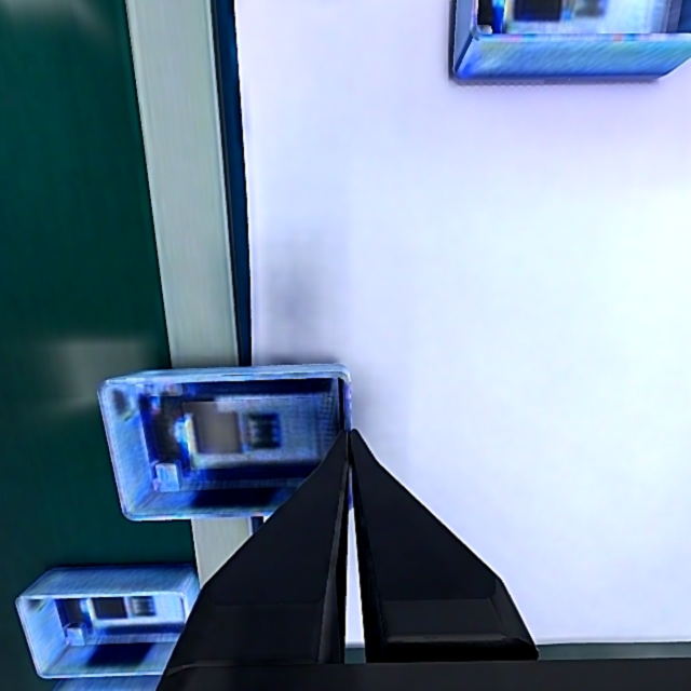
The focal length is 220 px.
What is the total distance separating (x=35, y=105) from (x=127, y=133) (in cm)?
5.0

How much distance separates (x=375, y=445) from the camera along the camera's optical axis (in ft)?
0.480

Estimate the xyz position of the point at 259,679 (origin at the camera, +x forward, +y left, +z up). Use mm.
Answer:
(25, 10, -38)

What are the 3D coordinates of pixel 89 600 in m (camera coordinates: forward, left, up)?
(0.167, 0.194, -0.193)

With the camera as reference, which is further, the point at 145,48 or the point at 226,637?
the point at 145,48

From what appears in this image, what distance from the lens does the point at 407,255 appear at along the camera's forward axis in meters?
0.128

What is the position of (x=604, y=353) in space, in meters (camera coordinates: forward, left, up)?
(0.138, -0.161, -0.005)

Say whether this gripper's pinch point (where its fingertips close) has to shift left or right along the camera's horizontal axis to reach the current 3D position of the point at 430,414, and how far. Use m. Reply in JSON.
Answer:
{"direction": "right", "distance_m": 0.053}

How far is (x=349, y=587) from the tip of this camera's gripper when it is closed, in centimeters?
14.5

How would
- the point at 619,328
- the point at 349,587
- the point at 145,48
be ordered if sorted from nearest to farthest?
1. the point at 145,48
2. the point at 619,328
3. the point at 349,587

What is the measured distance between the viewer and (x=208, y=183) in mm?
119

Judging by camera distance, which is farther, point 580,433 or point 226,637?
point 580,433

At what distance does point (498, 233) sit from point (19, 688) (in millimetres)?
503

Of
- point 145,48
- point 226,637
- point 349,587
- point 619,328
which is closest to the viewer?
point 226,637

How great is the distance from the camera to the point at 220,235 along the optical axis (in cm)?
12.3

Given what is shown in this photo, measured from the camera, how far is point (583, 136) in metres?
0.120

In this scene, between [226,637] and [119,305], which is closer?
[226,637]

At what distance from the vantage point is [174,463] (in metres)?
0.119

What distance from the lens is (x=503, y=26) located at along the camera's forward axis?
4.29 inches

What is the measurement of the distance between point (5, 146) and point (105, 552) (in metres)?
0.269

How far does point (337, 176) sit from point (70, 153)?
0.496ft

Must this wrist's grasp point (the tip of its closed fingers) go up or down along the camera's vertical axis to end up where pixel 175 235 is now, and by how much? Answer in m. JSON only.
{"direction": "up", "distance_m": 0.106}

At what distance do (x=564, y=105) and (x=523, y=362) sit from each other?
140 mm

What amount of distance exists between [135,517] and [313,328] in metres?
0.128

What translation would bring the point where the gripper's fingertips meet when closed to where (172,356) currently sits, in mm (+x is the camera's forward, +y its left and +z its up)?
(26, 106, 39)

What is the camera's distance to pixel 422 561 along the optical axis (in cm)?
3.6

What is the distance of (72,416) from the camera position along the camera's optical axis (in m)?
0.148
